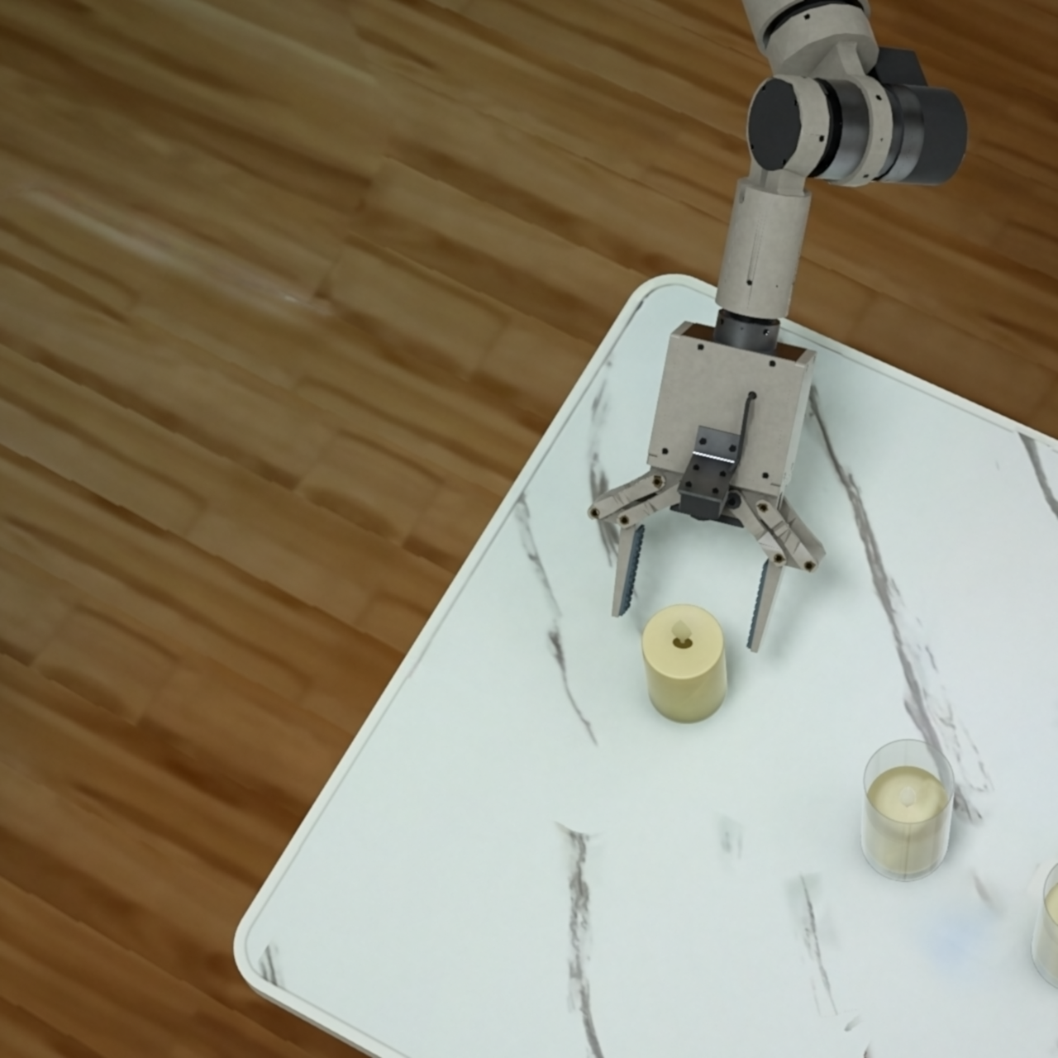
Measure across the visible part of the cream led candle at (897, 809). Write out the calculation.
True size: about 5.1 cm
Edges: (862, 808), (951, 812)
Size in pixels = sqrt((951 - 862)^2 + (812 - 808)^2) = 89 px
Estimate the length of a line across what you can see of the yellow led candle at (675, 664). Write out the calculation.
True size: about 4.9 cm
Edges: (644, 667), (725, 660)
Size in pixels = sqrt((725 - 644)^2 + (667 - 660)^2) = 81 px
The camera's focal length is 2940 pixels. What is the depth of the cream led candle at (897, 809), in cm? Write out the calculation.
Depth = focal length * true size / size in pixels = 2940 * 5.1 / 89 = 168.5 cm
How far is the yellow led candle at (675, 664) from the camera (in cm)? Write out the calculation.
Depth = focal length * true size / size in pixels = 2940 * 4.9 / 81 = 177.9 cm
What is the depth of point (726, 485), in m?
1.699
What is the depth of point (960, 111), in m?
1.704
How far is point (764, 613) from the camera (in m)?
1.746
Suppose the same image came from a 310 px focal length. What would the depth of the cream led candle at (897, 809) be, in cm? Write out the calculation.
Depth = focal length * true size / size in pixels = 310 * 5.1 / 89 = 17.8 cm
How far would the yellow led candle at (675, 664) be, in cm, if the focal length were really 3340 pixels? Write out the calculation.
Depth = focal length * true size / size in pixels = 3340 * 4.9 / 81 = 202.0 cm
